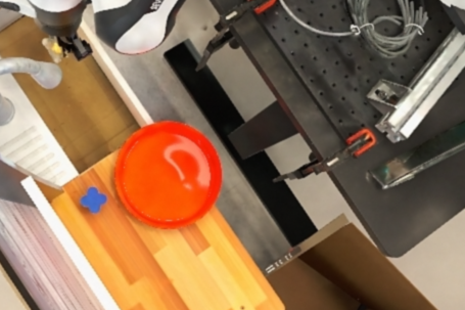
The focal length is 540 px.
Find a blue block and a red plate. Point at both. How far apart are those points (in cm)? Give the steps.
Blue block: at (96, 201), depth: about 86.3 cm
Red plate: at (168, 158), depth: about 92.3 cm
Offset across the image: about 13.4 cm
Depth offset = 92.3 - 86.3 = 6.0 cm
Straight-line distance = sqrt(offset across the image^2 + depth offset^2) = sqrt(13.4^2 + 6.0^2) = 14.7 cm
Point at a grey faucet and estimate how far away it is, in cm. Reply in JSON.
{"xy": [18, 64], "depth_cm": 70.8}
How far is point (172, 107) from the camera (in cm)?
152.8
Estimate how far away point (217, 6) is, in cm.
84.3
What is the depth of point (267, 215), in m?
1.52
